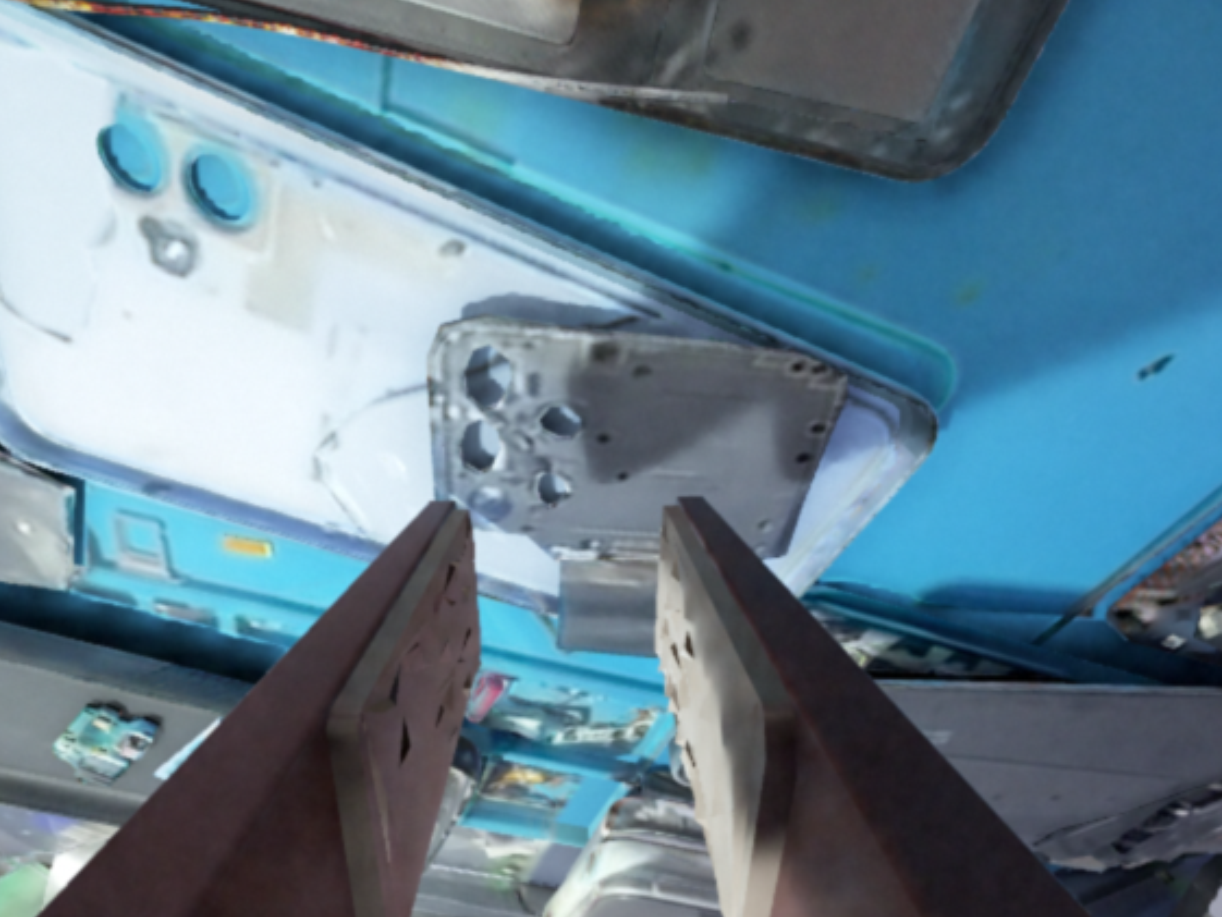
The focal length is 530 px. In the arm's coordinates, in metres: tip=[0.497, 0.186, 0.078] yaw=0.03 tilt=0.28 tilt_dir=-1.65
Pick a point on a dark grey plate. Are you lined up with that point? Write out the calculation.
Dark grey plate: pixel (689, 410)
Spot straight below the gripper: (573, 459)
Gap right in the image ≈ 0.020 m
Gap up in the image ≈ 0.010 m
Image right, in the arm's axes = (cos(yaw), sin(yaw)) = (cos(0.03), sin(0.03)) = (1.000, 0.030)
Image up, in the arm's axes = (-sin(yaw), cos(yaw)) = (-0.030, 1.000)
Move = gap right · image right + gap up · image up = 0.020 · (1.000, 0.030) + 0.010 · (-0.030, 1.000) = (0.020, 0.011) m
Target = tip + move = (0.497, 0.186) + (0.020, 0.011) = (0.517, 0.197) m
Distance to move = √(0.020² + 0.011²) = 0.023 m
Lined up (within 0.02 m)? 0.023 ≥ 0.02, so no
